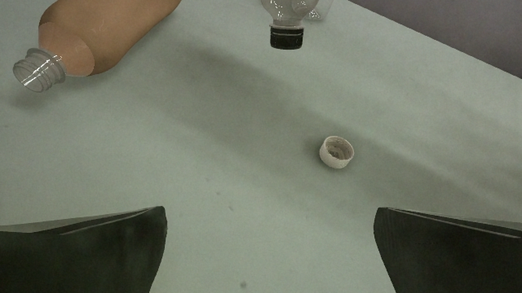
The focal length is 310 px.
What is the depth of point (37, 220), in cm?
20.5
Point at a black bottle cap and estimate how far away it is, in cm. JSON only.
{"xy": [280, 45], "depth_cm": 27.7}
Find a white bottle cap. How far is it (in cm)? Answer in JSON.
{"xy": [332, 150], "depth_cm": 30.7}
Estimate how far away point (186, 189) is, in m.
0.245
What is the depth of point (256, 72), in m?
0.362
